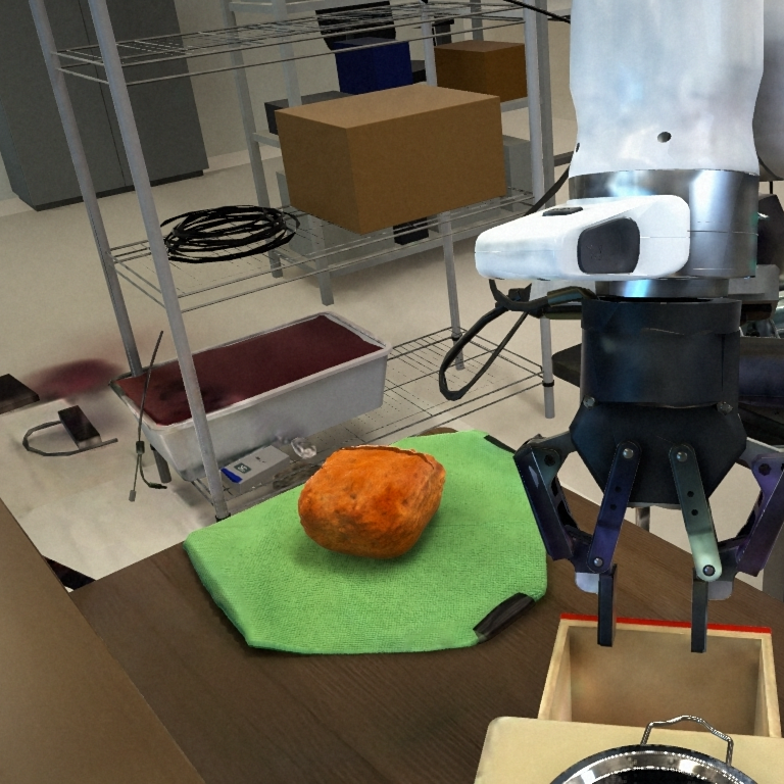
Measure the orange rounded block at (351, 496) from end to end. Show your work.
Physical size ≈ 10.7 cm
Edge pixels: (302, 488), (436, 511)
Size in the image = √((436 - 302)² + (511 - 488)²) = 136 px
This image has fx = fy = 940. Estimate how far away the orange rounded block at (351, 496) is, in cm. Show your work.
Depth = focal length · physical size / size in the image = 940 · 10.7 / 136 = 74.0 cm
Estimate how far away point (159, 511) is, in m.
2.130
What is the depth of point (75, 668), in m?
0.458
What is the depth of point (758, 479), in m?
0.438
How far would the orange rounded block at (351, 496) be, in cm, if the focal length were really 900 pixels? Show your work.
Depth = focal length · physical size / size in the image = 900 · 10.7 / 136 = 70.8 cm
